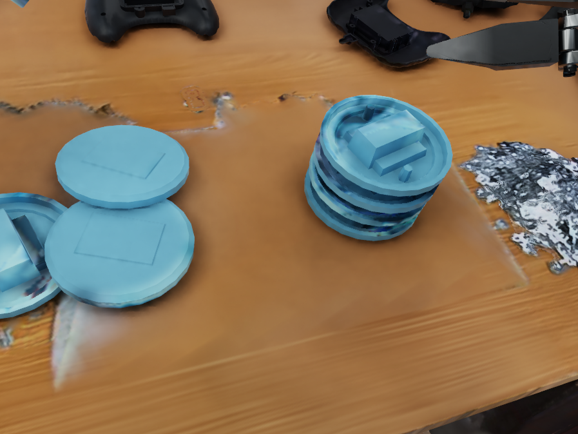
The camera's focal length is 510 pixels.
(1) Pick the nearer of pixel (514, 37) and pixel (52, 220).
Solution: pixel (514, 37)
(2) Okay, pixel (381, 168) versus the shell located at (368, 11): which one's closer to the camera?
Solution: pixel (381, 168)
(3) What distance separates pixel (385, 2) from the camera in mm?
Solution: 558 mm
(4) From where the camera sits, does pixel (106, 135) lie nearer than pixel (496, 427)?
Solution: yes
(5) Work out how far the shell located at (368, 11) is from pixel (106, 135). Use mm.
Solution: 306 mm
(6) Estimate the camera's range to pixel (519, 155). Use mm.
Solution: 441 mm
